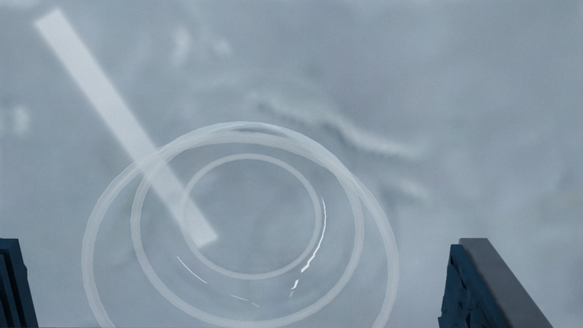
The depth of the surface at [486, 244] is 0.10m.
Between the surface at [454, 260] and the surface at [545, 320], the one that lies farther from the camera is the surface at [454, 260].
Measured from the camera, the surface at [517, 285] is 0.09m away.
